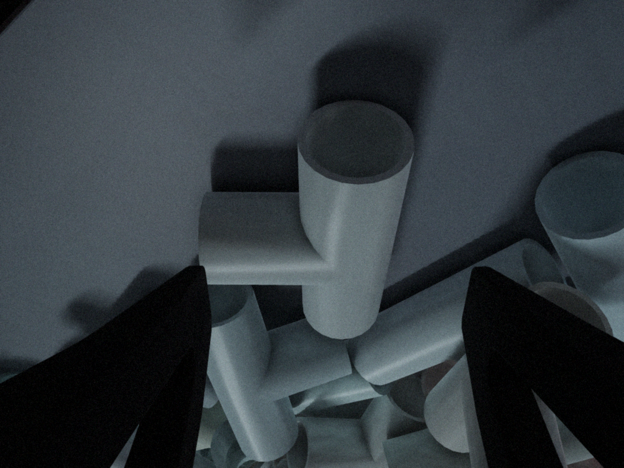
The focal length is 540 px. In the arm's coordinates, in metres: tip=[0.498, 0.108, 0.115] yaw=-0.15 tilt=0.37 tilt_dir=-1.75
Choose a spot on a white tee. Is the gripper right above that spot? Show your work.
White tee: at (321, 238)
Going straight down, the gripper lands at: (335, 204)
Gap right in the picture ≈ -0.003 m
Gap up in the picture ≈ -0.014 m
Picture right, in the arm's axes = (cos(yaw), sin(yaw)) = (cos(-0.15), sin(-0.15)) = (0.989, -0.149)
Picture up, in the arm's axes = (-sin(yaw), cos(yaw)) = (0.149, 0.989)
Move = gap right × picture right + gap up × picture up = -0.003 × (0.989, -0.149) + (-0.014) × (0.149, 0.989) = (-0.005, -0.013) m
Target = tip + move = (0.498, 0.108) + (-0.005, -0.013) = (0.493, 0.095) m
Distance to move = √((-0.005)² + (-0.013)²) = 0.014 m
Lined up (within 0.02 m)? 0.014 < 0.02, so yes
